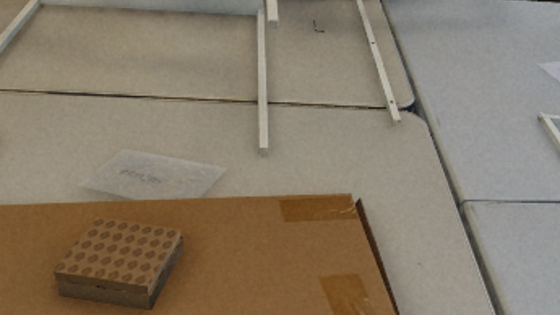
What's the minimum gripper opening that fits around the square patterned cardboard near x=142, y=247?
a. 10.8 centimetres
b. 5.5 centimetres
a
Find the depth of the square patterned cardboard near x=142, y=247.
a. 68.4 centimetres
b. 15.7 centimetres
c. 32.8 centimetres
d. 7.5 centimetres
a
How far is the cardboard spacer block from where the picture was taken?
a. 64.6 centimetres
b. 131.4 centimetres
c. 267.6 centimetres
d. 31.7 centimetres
a
